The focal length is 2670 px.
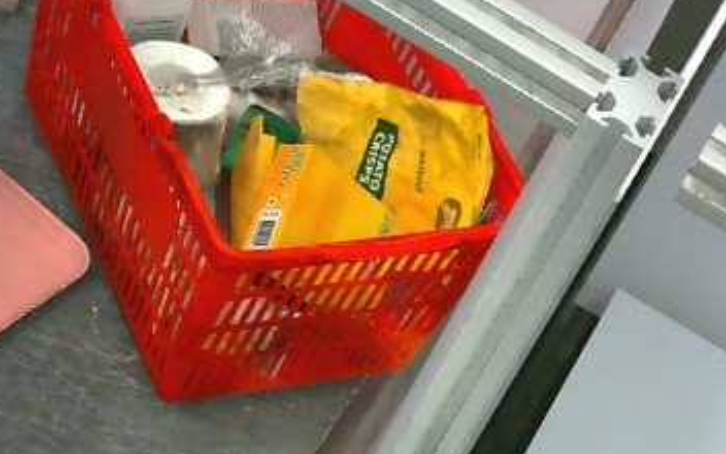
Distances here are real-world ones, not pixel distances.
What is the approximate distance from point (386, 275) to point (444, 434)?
0.921 metres

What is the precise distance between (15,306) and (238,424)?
0.218 m

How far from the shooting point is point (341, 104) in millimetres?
2387

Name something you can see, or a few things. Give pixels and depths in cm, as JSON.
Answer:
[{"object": "red basket", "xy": [337, 355], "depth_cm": 241.6}]

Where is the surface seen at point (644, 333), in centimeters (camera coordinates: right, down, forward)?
(27.3, 10.3, 257.2)

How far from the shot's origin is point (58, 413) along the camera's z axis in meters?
2.270

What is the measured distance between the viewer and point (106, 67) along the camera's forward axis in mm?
2304

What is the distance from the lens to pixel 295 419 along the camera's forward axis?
2.353 meters

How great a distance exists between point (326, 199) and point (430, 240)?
0.135 metres

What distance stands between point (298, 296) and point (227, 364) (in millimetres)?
158

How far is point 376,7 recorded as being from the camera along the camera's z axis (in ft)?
3.983

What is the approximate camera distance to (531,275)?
1259 millimetres

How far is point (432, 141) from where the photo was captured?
2349mm

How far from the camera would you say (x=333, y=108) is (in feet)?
7.817

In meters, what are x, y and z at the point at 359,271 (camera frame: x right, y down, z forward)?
(-0.003, 0.037, 2.237)

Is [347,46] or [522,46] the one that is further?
[347,46]
